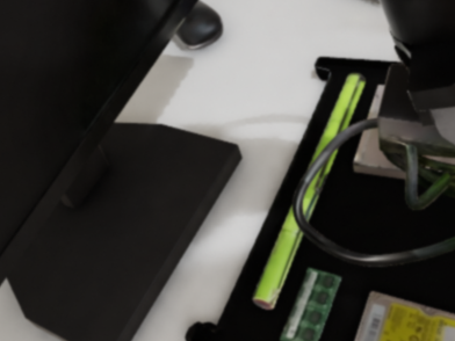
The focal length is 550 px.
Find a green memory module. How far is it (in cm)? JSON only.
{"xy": [304, 309], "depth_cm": 43.4}
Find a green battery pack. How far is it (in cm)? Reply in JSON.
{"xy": [264, 300], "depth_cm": 43.1}
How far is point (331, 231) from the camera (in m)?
0.473
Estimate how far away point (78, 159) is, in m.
0.411
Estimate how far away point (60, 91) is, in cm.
39.2
